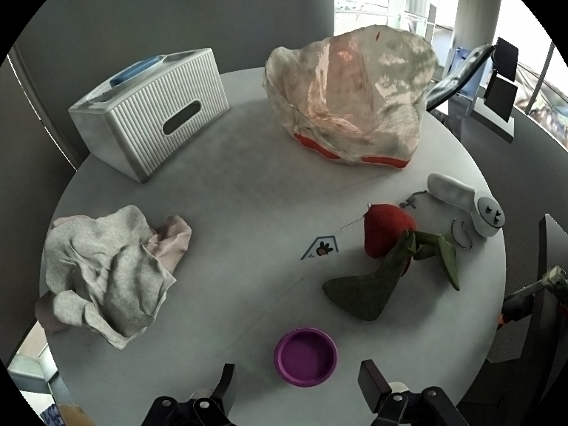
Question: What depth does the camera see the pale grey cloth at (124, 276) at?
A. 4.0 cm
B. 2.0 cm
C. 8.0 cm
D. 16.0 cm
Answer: D

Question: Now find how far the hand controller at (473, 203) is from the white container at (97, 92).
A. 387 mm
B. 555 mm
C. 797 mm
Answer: C

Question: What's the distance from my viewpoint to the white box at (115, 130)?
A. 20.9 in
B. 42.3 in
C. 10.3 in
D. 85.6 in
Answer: C

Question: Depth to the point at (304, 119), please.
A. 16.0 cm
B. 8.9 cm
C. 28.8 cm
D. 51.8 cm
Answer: C

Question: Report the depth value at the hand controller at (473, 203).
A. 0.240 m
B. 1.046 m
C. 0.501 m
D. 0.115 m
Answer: A

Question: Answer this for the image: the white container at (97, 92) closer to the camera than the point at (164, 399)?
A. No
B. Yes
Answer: A

